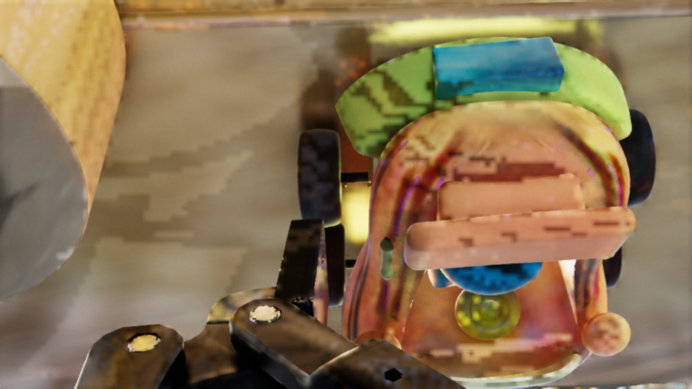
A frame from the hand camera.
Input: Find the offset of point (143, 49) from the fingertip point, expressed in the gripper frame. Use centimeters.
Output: 9.1 left / 3.7 up / 3.0 forward
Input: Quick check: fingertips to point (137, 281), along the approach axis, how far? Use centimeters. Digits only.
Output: 7.8
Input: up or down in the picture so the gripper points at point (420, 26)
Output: up
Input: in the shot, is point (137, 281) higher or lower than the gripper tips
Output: lower
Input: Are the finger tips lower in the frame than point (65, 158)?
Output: yes
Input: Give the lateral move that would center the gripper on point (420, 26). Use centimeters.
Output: 1.8 left
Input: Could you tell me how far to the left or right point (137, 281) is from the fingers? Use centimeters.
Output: 11.6 left
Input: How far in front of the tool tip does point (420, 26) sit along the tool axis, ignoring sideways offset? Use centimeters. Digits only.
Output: 3.1
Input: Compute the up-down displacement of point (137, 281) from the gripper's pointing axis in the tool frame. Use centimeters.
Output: 5.9 down
